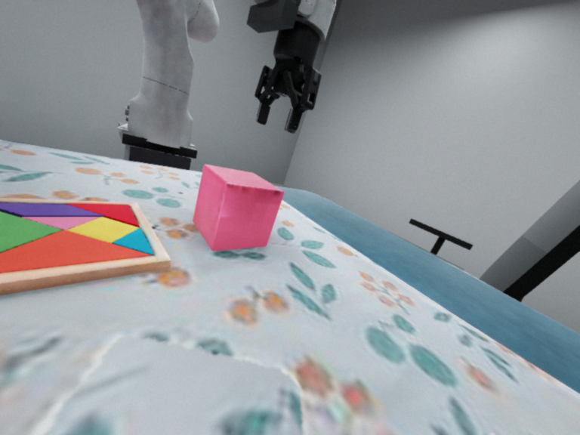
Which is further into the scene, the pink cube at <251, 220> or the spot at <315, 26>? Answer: the spot at <315, 26>
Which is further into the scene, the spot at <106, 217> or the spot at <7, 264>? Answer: the spot at <106, 217>
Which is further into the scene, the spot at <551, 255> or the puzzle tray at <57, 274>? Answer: the spot at <551, 255>
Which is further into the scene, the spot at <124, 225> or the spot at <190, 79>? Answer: the spot at <190, 79>
